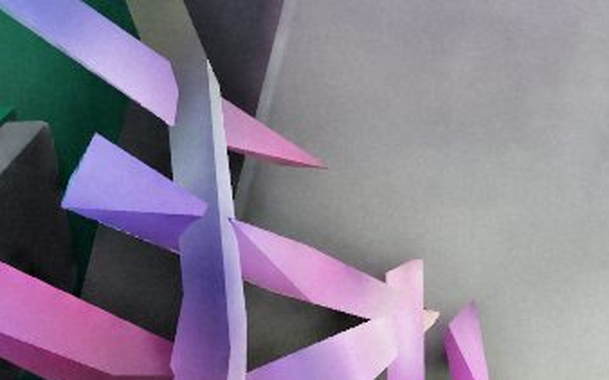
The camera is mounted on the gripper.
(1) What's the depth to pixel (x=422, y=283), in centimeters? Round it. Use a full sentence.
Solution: The distance between the lens and pixel (x=422, y=283) is 5 centimeters.
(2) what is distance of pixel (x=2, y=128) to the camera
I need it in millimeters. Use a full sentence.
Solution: In camera coordinates, pixel (x=2, y=128) has a depth of 76 millimeters.
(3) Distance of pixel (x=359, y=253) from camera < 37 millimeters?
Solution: nope
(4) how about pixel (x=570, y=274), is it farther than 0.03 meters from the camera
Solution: yep
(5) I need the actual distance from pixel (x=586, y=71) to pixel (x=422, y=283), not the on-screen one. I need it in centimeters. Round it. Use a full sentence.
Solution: The estimated distance from pixel (x=422, y=283) to pixel (x=586, y=71) is 2 centimeters.
